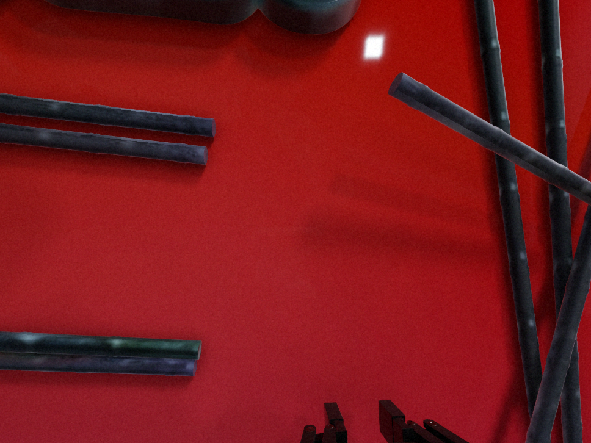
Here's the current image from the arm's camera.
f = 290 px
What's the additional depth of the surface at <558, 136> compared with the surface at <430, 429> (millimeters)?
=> Approximately 79 mm
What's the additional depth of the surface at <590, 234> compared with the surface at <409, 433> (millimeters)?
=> Approximately 70 mm
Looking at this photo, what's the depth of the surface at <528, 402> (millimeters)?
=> Approximately 207 mm
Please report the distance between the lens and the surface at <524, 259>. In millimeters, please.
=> Approximately 207 mm
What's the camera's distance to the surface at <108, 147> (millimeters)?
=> Approximately 184 mm
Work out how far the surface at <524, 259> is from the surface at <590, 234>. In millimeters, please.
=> Approximately 46 mm
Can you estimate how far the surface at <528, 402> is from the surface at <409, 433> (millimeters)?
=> Approximately 142 mm
